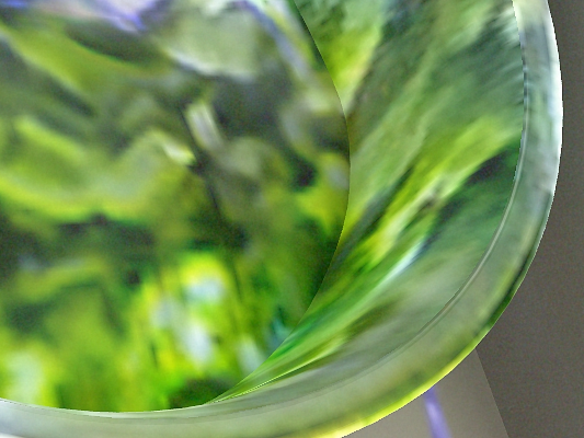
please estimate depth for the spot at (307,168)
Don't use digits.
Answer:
Fifty centimetres
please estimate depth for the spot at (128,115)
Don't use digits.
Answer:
Forty-nine centimetres
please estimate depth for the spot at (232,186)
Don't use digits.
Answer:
Forty-nine centimetres
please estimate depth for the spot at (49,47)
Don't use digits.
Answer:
Forty-nine centimetres
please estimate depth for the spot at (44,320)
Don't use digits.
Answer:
Forty-five centimetres
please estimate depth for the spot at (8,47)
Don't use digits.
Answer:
Forty-eight centimetres
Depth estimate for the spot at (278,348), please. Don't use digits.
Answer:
Forty-seven centimetres
